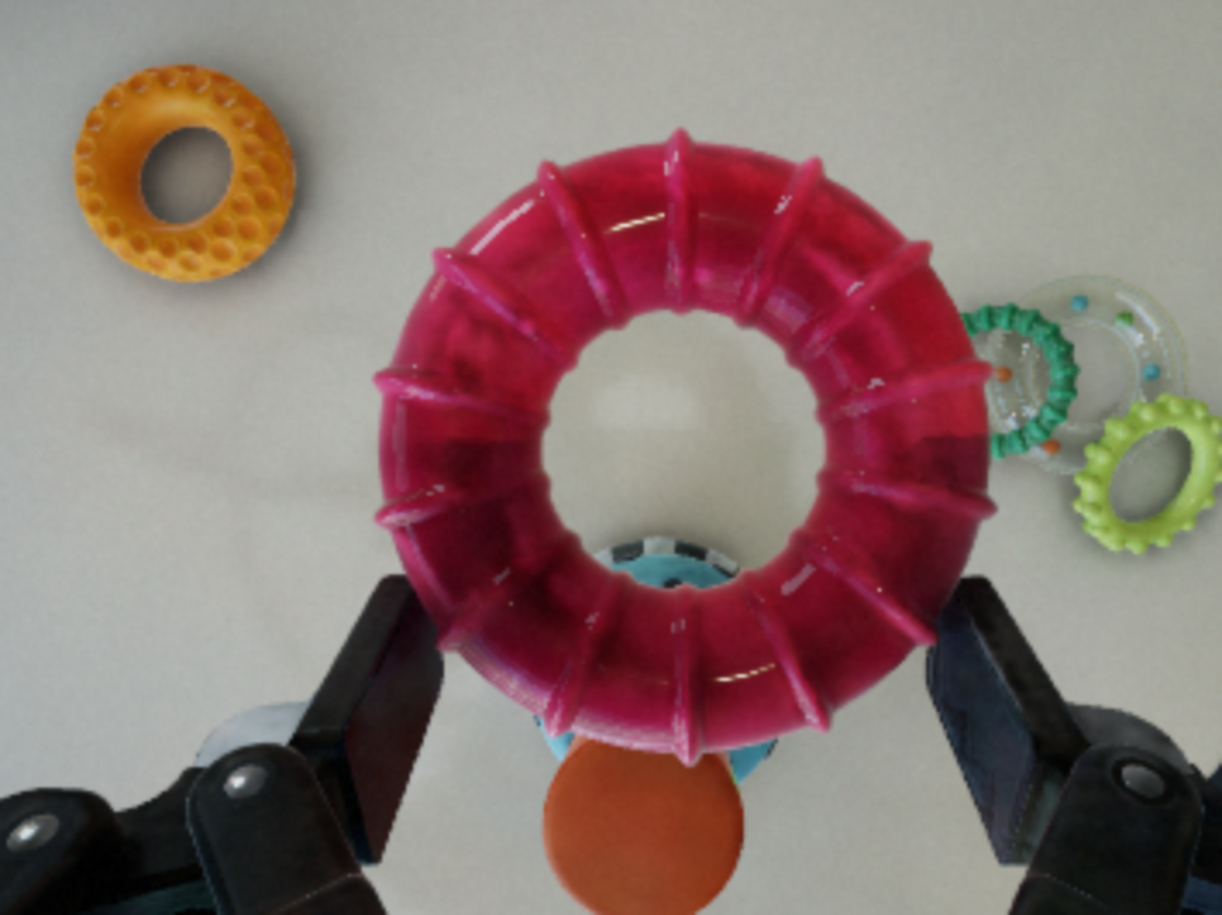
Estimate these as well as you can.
What's the depth of the clear ring rattle at 1134,318 in this frame? A rough figure will do.
33 cm

What's the depth of the red ring at 703,693 in this frame? A rough figure will do.
11 cm

What's the depth of the orange ring at 184,87 in this frame? A rough figure will do.
33 cm

What's the depth of the dark green ring at 1061,400 in this frame? A rough figure will do.
32 cm

Tell me if the red ring at 703,693 is wider than 4.2 cm.
yes

